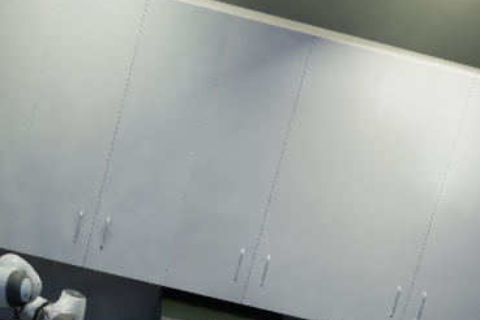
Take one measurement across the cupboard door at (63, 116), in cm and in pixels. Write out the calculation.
True size ≈ 26.5 cm
Edges: (33, 109), (116, 129)
Size in pixels = √((116 − 33)² + (129 − 109)²) = 85 px
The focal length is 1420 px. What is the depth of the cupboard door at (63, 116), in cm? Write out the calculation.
Distance from the camera = focal length × true size ÷ size in pixels = 1420 × 26.5 ÷ 85 = 442.7 cm
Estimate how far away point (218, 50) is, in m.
4.455
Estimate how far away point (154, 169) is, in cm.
453.3
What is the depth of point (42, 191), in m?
4.529
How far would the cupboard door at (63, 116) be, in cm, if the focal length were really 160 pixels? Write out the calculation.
Distance from the camera = focal length × true size ÷ size in pixels = 160 × 26.5 ÷ 85 = 49.9 cm
